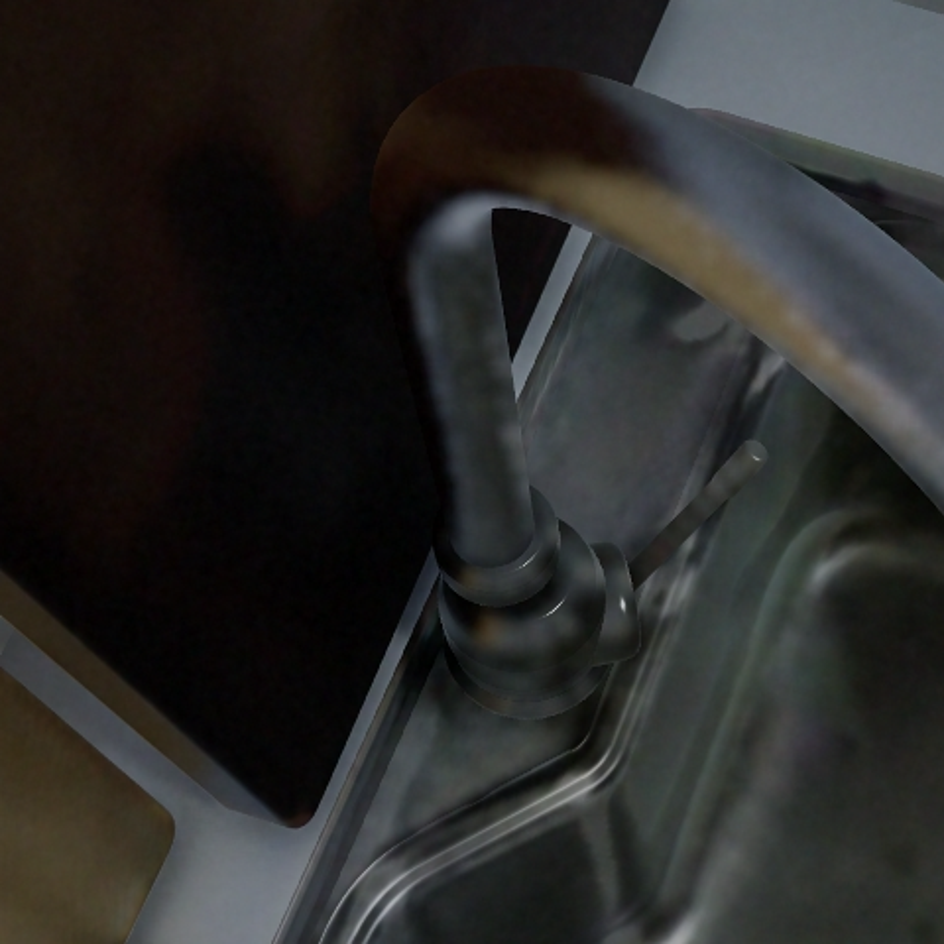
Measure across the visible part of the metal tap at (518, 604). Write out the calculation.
Actual span ≈ 5.4 cm
Endpoints: (442, 624), (629, 577)
Span in pixels = √((629 - 442)² + (624 - 577)²) = 193 px
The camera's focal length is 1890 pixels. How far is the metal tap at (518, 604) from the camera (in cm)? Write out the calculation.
Distance from the camera = focal length × actual span / span in pixels = 1890 × 5.4 / 193 = 52.9 cm
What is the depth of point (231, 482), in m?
0.435
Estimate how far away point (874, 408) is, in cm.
26.1
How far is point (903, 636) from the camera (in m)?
0.744
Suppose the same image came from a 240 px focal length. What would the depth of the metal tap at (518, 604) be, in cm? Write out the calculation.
Distance from the camera = focal length × actual span / span in pixels = 240 × 5.4 / 193 = 6.7 cm
